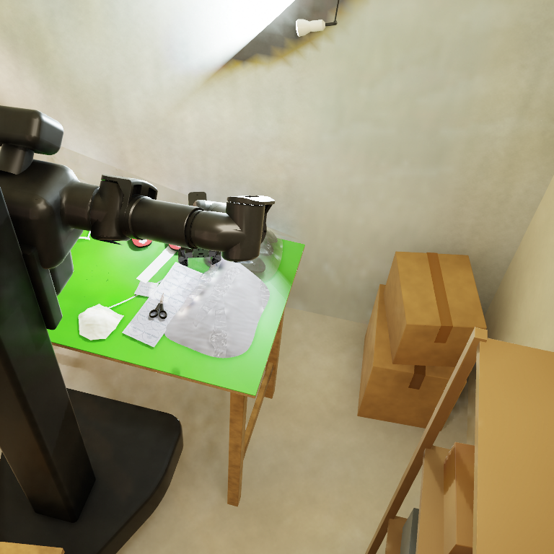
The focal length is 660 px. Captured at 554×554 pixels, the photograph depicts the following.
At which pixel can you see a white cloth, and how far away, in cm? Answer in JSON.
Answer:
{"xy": [96, 319], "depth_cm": 187.1}

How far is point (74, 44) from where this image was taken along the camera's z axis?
228.5 centimetres

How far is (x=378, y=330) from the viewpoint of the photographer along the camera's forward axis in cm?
255.6

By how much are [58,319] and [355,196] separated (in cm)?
131.5

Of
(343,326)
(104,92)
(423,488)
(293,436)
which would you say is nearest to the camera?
(423,488)

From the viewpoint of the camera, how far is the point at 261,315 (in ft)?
6.387

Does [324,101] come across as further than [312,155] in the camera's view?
No

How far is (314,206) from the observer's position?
2589 mm

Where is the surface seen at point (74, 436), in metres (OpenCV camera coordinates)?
(-0.585, 0.462, 1.901)

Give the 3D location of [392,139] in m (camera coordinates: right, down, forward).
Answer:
(0.403, -0.478, 2.286)

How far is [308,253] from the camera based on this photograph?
2.790 metres

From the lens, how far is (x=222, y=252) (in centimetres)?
130.4

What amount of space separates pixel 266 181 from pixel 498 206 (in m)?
0.868

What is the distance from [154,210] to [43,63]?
1.366 metres

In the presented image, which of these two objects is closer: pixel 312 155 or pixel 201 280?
pixel 201 280

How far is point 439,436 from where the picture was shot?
105.74 inches

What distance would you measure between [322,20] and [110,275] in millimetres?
1008

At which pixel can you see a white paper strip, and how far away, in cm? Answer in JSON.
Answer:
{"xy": [154, 267], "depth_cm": 204.3}

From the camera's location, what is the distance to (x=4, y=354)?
1393 millimetres
